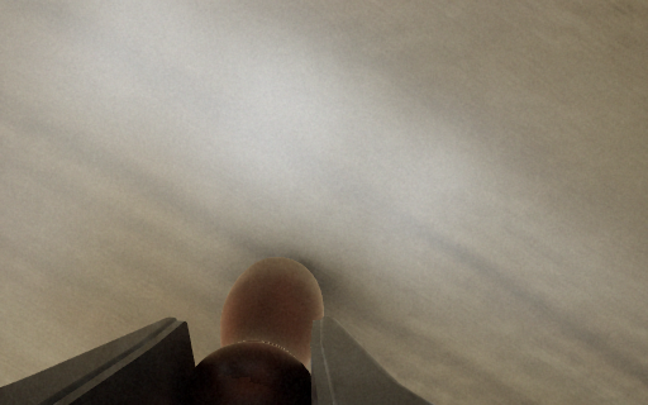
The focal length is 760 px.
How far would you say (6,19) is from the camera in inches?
6.07

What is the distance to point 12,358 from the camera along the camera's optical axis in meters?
0.16

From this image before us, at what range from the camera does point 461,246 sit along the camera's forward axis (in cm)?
16.1

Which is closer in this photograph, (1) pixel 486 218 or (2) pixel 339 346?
(2) pixel 339 346

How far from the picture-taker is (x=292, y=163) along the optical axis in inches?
6.23

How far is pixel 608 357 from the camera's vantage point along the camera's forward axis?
0.16 m

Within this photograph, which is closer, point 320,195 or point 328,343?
point 328,343

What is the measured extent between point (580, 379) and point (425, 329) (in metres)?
0.04

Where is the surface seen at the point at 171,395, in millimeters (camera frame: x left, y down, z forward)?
(17, 22, 85)

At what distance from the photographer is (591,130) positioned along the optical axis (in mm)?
157

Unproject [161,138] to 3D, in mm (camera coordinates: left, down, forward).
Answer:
(34, -13, 158)

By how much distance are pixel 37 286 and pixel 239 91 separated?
6.0 centimetres

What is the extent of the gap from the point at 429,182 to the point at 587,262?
0.04 meters

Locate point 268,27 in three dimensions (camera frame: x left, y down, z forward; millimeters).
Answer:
(11, -36, 154)

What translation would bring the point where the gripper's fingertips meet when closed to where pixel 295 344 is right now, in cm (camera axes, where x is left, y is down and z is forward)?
(-0.6, 0.3, 1.6)

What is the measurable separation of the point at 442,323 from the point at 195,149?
0.06 m

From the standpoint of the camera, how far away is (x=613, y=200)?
6.27 inches

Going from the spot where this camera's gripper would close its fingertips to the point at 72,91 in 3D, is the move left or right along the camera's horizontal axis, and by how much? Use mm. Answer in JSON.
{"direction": "left", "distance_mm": 42}

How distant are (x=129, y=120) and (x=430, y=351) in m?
0.08

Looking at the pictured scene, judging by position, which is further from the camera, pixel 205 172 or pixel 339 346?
pixel 205 172

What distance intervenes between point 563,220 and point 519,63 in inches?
1.35

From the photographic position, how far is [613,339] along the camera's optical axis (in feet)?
0.54

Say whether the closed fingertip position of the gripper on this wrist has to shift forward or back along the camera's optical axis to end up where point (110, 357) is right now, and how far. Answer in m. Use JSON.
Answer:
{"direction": "back", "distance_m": 0.030}

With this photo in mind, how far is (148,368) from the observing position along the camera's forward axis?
2.93 inches

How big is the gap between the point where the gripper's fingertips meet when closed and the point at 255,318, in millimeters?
19
